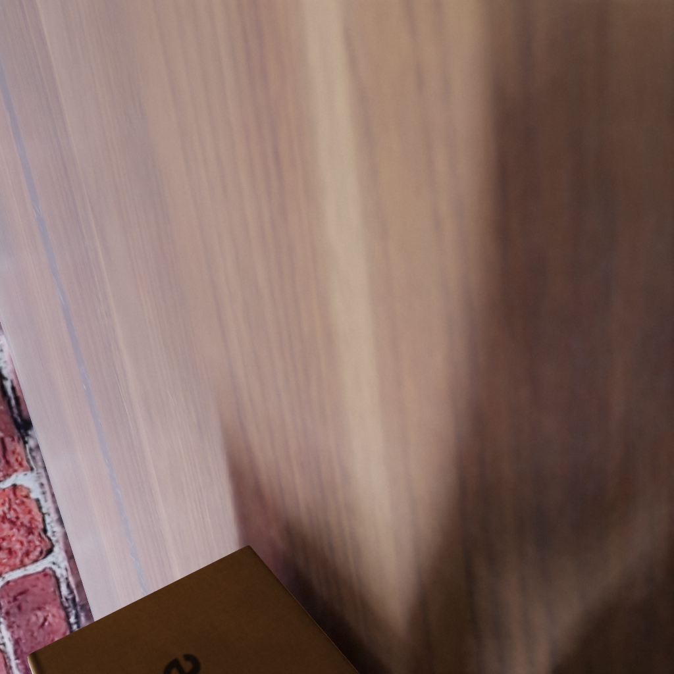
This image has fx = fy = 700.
What distance separates the surface at <590, 57> from the camera, in mm? Just the number.
=> 82
Estimate the camera's range to the surface at <645, 549>. Measure in mm. Just the number.
=> 98
Of the surface at <20, 9> and the surface at <207, 593>, which one is farther from the camera?
=> surface at <20, 9>
depth from camera for the surface at <156, 644>
Measure in mm. Just the number.
=> 185
In this image, which is closer: the surface at <332, 70> or the surface at <526, 257>?
=> surface at <526, 257>
Distance between the surface at <20, 9> and the surface at <207, 593> please
Measure in mm. Just the number.
=> 224
how far between the surface at <590, 57> and the surface at <156, 644>
Measure in mm. Just the number.
=> 173
